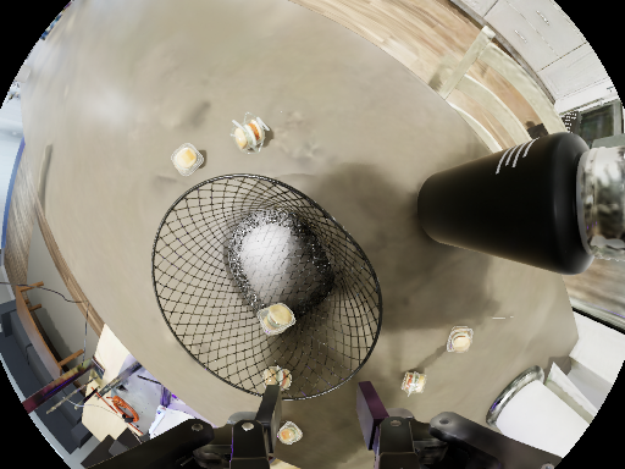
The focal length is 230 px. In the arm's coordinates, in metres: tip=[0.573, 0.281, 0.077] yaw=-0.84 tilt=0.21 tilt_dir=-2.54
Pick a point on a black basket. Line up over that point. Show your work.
Black basket: at (297, 192)
Going straight down, the gripper lands at: (319, 299)
Error right in the picture ≈ -0.017 m
Error up in the picture ≈ 0.115 m
Picture right, in the arm's axes = (cos(yaw), sin(yaw)) = (cos(-0.84), sin(-0.84)) = (0.667, -0.745)
Picture up, in the arm's axes = (-sin(yaw), cos(yaw)) = (0.745, 0.667)
Move = error right × picture right + error up × picture up = -0.017 × (0.667, -0.745) + 0.115 × (0.745, 0.667) = (0.074, 0.089) m
Target = tip + move = (0.573, 0.281) + (0.074, 0.089) = (0.647, 0.370) m
Distance to move = √(0.074² + 0.089²) = 0.116 m
Lined up already (within 0.02 m)? 0.116 ≥ 0.02, so no
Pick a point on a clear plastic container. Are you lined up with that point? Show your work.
Clear plastic container: at (276, 319)
Going straight down, the gripper lands at: (319, 299)
Error right in the picture ≈ -0.046 m
Error up in the picture ≈ -0.010 m
Picture right, in the arm's axes = (cos(yaw), sin(yaw)) = (cos(-0.84), sin(-0.84)) = (0.667, -0.745)
Picture up, in the arm's axes = (-sin(yaw), cos(yaw)) = (0.745, 0.667)
Move = error right × picture right + error up × picture up = -0.046 × (0.667, -0.745) + (-0.010) × (0.745, 0.667) = (-0.038, 0.028) m
Target = tip + move = (0.573, 0.281) + (-0.038, 0.028) = (0.535, 0.309) m
Distance to move = √((-0.038)² + 0.028²) = 0.047 m
Lined up (within 0.02 m)? 0.047 ≥ 0.02, so no
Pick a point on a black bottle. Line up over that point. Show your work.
Black bottle: at (474, 207)
Going straight down, the gripper lands at: (319, 299)
Error right in the picture ≈ 0.114 m
Error up in the picture ≈ 0.109 m
Picture right, in the arm's axes = (cos(yaw), sin(yaw)) = (cos(-0.84), sin(-0.84)) = (0.667, -0.745)
Picture up, in the arm's axes = (-sin(yaw), cos(yaw)) = (0.745, 0.667)
Move = error right × picture right + error up × picture up = 0.114 × (0.667, -0.745) + 0.109 × (0.745, 0.667) = (0.157, -0.012) m
Target = tip + move = (0.573, 0.281) + (0.157, -0.012) = (0.730, 0.269) m
Distance to move = √(0.157² + (-0.012)²) = 0.157 m
Lined up already (within 0.02 m)? 0.157 ≥ 0.02, so no
